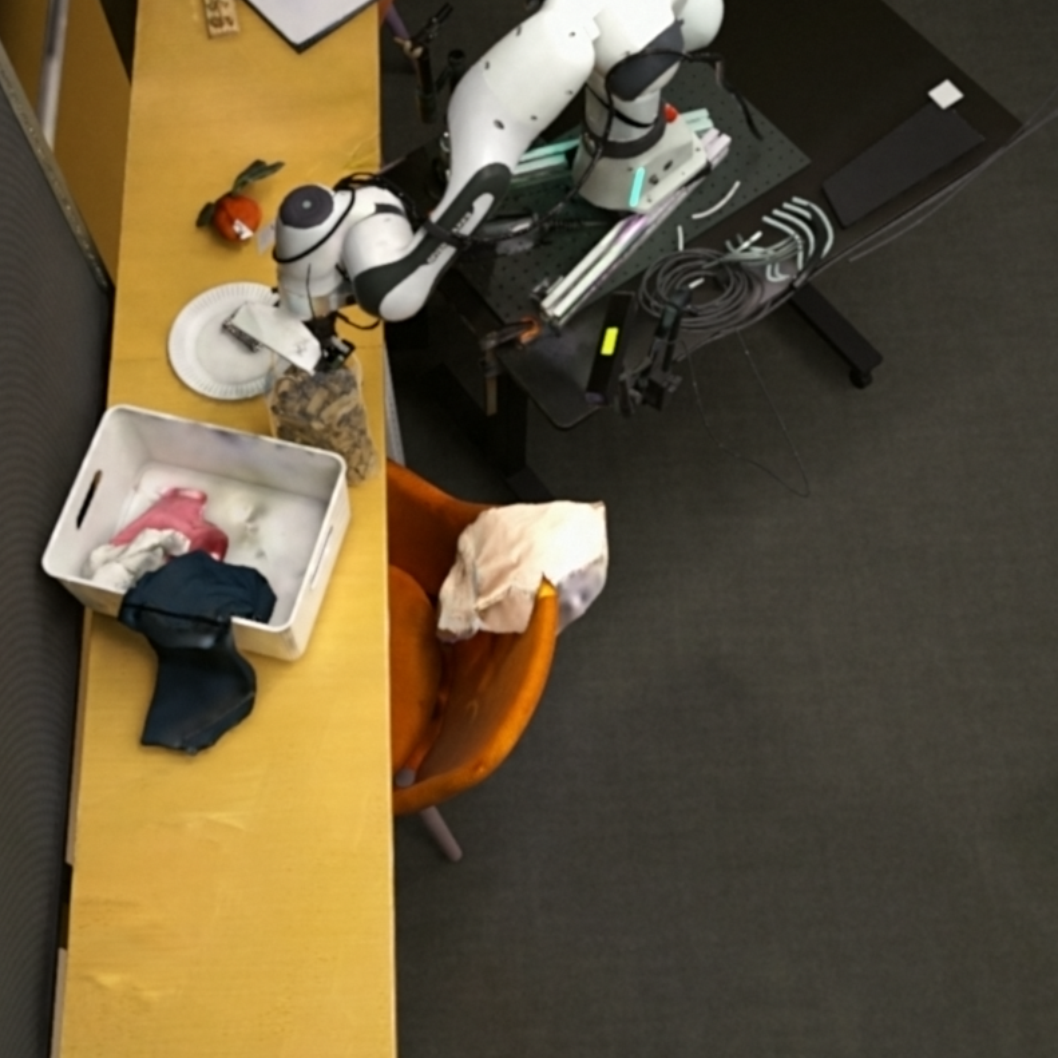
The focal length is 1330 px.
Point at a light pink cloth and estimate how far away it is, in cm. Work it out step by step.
Pixel: (555, 537)
Edge pixels: (449, 575), (607, 565)
Size in the image = √((607 - 449)² + (575 - 565)²) = 158 px
Physical size ≈ 25.0 cm
Depth = focal length × physical size / size in the image = 1330 × 25.0 / 158 = 210.4 cm
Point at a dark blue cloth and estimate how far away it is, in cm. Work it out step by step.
Pixel: (195, 661)
Edge pixels: (166, 748), (209, 553)
Size in the image = √((209 - 166)² + (748 - 553)²) = 200 px
Physical size ≈ 29.1 cm
Depth = focal length × physical size / size in the image = 1330 × 29.1 / 200 = 193.5 cm
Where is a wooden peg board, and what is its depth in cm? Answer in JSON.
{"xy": [214, 3], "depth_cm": 248.8}
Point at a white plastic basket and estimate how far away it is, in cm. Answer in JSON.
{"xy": [264, 502], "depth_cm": 209.1}
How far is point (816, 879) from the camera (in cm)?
255.7
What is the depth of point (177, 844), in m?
1.895
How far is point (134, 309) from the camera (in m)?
2.251
